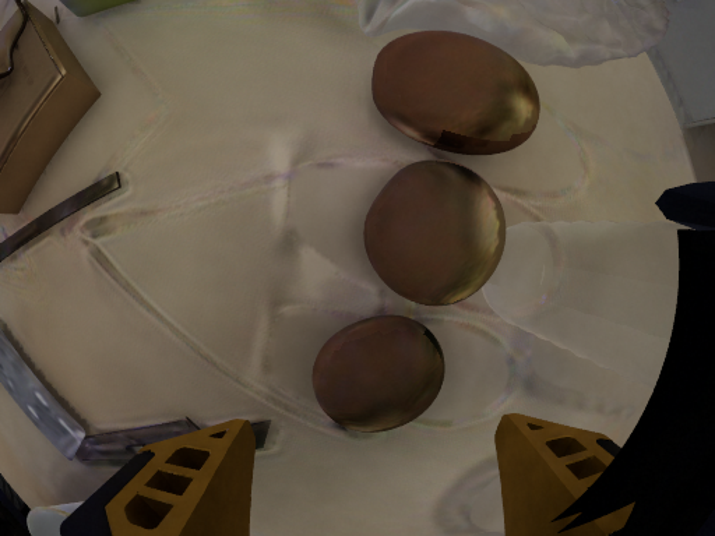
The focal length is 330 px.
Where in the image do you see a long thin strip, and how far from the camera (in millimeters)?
(59,217), 126 millimeters

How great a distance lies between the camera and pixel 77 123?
0.410 feet

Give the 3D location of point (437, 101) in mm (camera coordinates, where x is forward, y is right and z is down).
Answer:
(112, 31, -65)

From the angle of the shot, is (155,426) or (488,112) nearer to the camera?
(488,112)

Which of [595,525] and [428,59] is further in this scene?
[428,59]

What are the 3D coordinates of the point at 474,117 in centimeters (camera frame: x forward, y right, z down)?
(11.5, 4.6, -6.0)

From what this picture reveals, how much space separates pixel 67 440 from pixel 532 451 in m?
0.263

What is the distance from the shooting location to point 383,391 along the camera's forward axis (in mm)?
120

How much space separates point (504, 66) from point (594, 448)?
5.64 inches

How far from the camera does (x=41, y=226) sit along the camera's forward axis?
124 mm

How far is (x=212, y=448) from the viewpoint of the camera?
0.242 feet

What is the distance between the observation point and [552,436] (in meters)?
0.075

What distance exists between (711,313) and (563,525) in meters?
0.076

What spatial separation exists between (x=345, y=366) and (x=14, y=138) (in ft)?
0.659

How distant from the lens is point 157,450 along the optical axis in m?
0.068

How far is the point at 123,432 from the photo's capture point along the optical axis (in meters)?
0.144

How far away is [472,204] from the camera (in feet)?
0.366

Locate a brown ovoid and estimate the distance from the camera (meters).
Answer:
(387, 374), 0.120 meters
